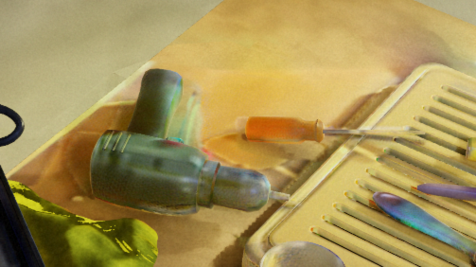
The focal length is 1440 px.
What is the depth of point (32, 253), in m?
0.767
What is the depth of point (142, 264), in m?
1.216
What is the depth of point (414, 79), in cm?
150.8
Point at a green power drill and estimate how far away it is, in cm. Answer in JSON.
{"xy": [174, 173], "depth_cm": 129.9}
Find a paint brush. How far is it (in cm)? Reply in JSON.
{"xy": [414, 215], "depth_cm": 130.9}
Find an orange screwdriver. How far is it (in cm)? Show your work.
Position in the image: (267, 129)
Edge pixels: (245, 130), (402, 130)
Size in pixels = 402 − 245 = 157 px
Actual size ≈ 15.6 cm
Distance = focal length × actual size ÷ size in pixels = 1440 × 15.6 ÷ 157 = 143.1 cm
